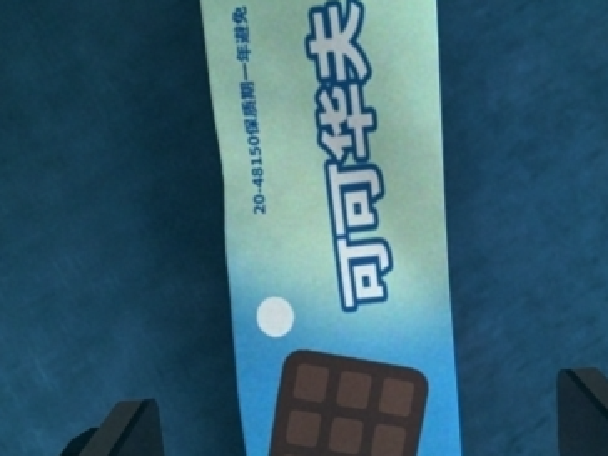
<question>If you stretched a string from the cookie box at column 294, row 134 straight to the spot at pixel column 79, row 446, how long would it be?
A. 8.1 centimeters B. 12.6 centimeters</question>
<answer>A</answer>
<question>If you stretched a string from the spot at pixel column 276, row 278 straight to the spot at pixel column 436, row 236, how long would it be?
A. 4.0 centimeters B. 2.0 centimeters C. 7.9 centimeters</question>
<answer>A</answer>
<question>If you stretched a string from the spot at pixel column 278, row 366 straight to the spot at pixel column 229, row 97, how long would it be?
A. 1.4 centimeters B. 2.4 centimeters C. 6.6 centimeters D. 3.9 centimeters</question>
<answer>C</answer>
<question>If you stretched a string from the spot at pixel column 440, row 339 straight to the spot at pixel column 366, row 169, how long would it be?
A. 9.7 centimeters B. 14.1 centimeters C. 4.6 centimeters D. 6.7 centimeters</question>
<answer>C</answer>
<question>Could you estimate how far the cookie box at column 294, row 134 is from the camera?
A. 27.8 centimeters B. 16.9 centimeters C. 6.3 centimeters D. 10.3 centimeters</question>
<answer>B</answer>
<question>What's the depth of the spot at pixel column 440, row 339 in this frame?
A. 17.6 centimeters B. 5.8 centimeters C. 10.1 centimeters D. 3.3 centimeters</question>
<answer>A</answer>
